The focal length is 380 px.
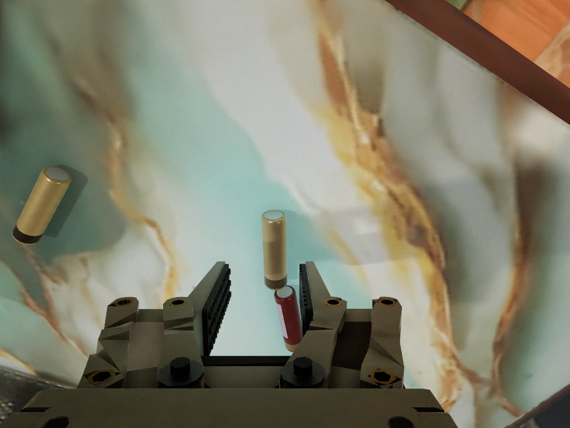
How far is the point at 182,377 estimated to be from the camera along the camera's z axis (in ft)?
0.28

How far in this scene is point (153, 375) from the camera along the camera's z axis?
95mm

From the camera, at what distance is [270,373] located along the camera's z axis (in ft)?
0.32

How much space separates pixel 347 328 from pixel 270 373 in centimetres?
3.7

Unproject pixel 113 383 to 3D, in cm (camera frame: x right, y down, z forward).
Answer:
(-3.9, 3.8, 8.5)

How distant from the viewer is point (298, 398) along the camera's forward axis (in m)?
0.07

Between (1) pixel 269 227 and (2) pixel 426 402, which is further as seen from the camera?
(1) pixel 269 227

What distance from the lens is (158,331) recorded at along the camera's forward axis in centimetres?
12.5

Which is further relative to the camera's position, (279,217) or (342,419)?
(279,217)

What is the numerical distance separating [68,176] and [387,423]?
19.4 cm

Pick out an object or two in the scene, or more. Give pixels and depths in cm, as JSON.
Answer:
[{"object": "gold battery", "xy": [276, 223], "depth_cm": 20.1}]

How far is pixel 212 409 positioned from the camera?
70 millimetres

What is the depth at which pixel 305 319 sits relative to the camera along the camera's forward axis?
5.46 inches

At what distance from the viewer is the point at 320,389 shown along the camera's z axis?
0.250ft

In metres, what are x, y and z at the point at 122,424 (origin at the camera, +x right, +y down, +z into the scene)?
(-0.029, 0.037, 0.067)

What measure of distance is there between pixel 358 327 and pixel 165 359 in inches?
2.45

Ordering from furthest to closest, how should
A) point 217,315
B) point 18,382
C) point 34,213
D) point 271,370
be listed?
1. point 18,382
2. point 34,213
3. point 217,315
4. point 271,370
